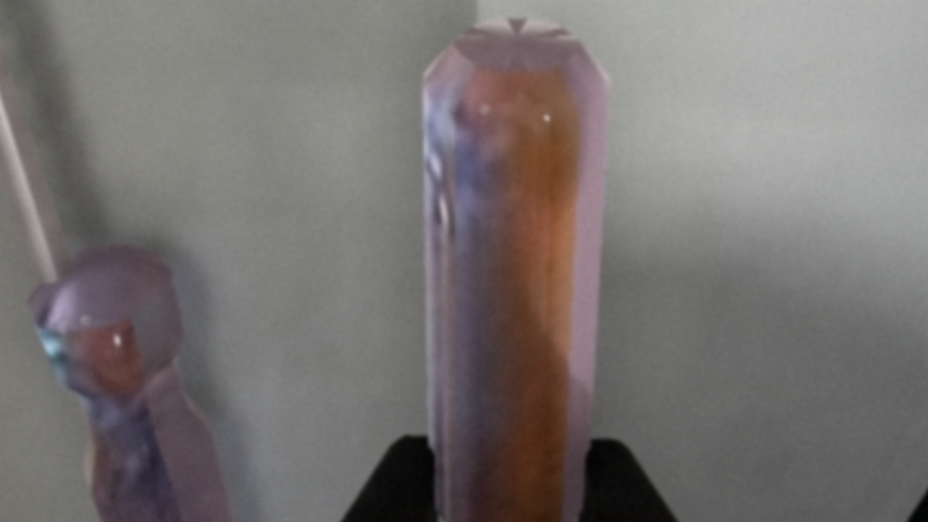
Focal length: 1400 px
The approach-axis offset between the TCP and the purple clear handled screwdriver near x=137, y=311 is 0.3 inches.
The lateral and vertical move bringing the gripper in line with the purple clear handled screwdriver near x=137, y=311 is 1.2 inches left and 0.5 inches up.
